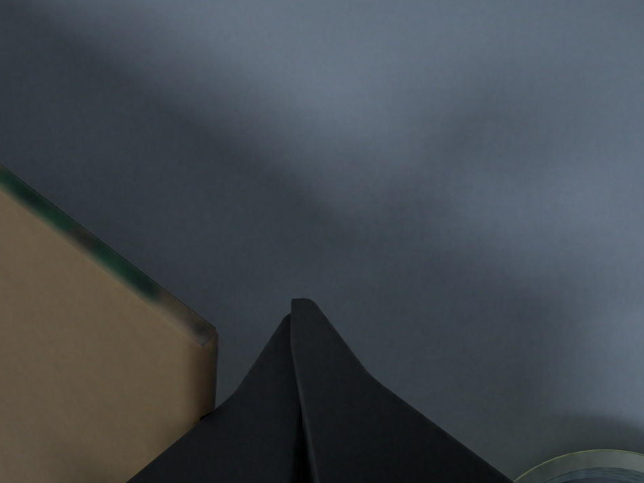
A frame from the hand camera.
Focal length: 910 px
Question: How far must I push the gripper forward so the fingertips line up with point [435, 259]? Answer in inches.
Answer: 7.6 inches forward.

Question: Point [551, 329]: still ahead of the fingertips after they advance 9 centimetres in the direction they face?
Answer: yes

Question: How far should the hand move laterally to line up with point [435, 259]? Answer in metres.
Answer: Best guess: 0.054 metres right.

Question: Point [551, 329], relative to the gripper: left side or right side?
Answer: Point [551, 329]? right.

